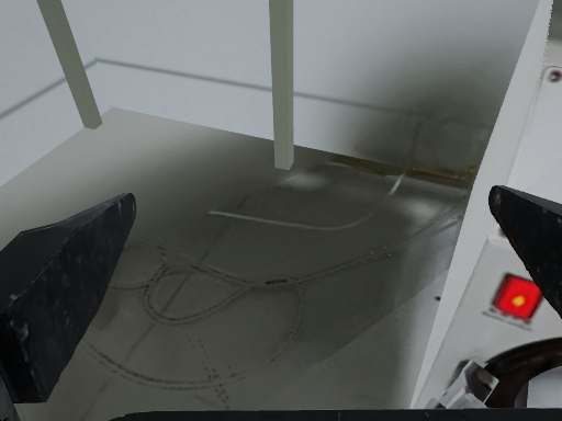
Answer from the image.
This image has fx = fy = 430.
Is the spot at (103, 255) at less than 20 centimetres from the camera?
Yep
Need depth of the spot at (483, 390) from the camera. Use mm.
Depth: 289 millimetres.
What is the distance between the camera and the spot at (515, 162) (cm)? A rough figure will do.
24 centimetres, roughly.
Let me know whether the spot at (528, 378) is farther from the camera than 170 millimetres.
Yep
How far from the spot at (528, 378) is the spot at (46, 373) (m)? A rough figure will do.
Around 0.33 metres.
